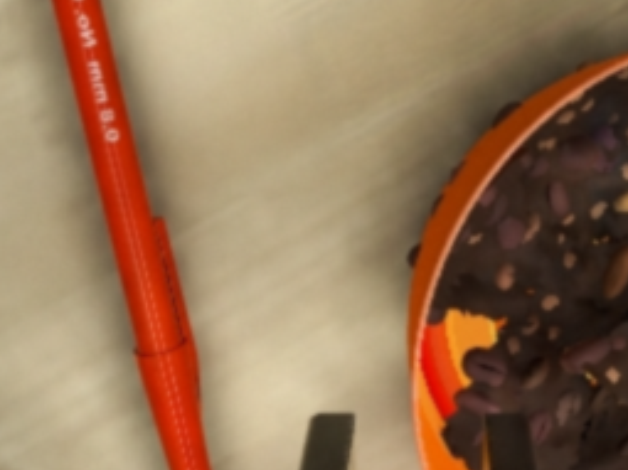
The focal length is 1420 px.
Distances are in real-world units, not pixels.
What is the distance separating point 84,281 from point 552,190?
0.303 feet

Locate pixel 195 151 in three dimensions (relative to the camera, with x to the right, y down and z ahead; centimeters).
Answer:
(-2.2, -1.6, 27.3)

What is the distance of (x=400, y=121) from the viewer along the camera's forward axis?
0.916ft

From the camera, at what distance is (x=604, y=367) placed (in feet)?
0.870

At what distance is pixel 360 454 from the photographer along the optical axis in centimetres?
29.5

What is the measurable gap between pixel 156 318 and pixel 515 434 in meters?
0.095

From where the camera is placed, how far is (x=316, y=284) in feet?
0.932

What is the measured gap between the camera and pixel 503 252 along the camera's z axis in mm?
277

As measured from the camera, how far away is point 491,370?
10.99 inches

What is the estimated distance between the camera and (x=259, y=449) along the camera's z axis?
0.953 feet

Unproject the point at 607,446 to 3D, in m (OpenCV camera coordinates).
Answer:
(0.062, 0.045, 0.294)

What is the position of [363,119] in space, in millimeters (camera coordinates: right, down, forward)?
(10, -23, 278)

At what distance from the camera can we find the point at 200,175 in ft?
0.899

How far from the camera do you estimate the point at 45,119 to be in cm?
26.6

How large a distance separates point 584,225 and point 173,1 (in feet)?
0.299

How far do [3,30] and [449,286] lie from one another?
9.6cm

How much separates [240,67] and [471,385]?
77 millimetres
